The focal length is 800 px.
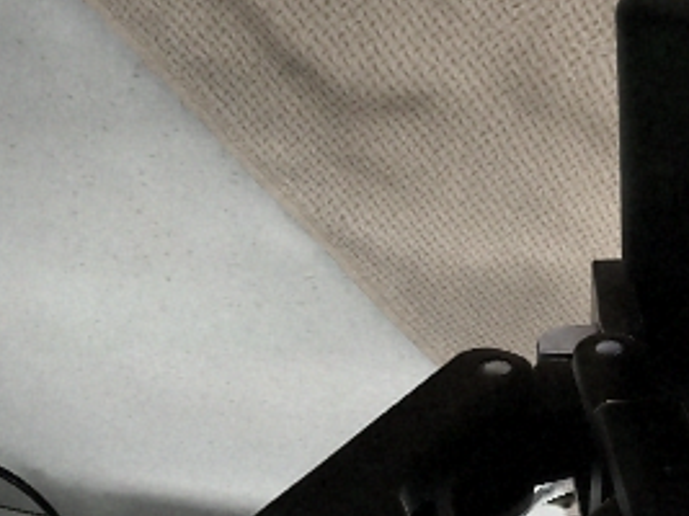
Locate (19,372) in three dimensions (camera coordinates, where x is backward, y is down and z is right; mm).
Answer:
(-451, 68, -197)

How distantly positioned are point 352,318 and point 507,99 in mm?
140

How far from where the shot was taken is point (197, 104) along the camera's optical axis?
0.972ft

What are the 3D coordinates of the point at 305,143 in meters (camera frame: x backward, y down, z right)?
(-0.303, -0.044, -0.015)

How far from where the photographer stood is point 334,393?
0.418 metres

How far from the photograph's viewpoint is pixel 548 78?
0.867 ft

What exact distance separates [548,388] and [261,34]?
18.8 cm

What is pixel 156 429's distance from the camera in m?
0.470

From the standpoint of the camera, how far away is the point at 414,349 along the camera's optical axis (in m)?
0.384

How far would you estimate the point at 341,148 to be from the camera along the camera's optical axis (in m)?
0.301

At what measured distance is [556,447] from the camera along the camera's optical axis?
120mm

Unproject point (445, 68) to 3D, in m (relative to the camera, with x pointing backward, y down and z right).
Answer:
(-0.269, -0.066, 0.034)

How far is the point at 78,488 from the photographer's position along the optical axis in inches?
21.58

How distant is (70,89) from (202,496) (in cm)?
31.8

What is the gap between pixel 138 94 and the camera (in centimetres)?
30.0
